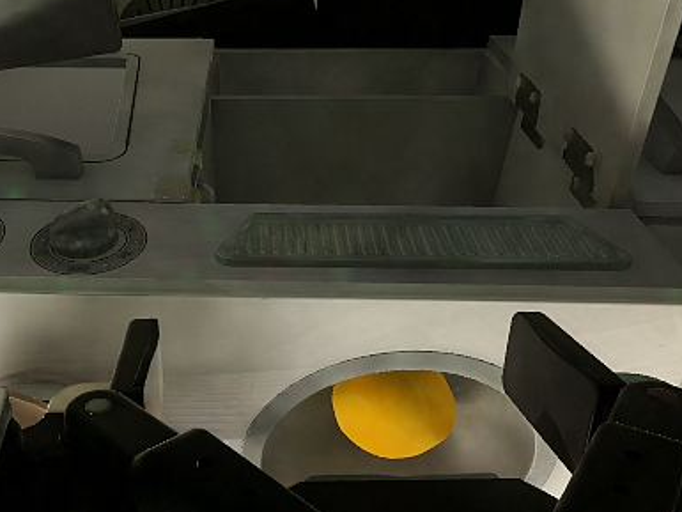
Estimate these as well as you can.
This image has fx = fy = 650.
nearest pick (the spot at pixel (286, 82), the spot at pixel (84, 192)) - the spot at pixel (84, 192)
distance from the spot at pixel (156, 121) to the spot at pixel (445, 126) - 23.0 cm
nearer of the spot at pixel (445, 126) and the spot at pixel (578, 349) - the spot at pixel (578, 349)
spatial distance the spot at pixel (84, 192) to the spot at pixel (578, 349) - 28.8 cm
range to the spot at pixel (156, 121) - 43.8 cm
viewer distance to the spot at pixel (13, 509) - 9.9 cm
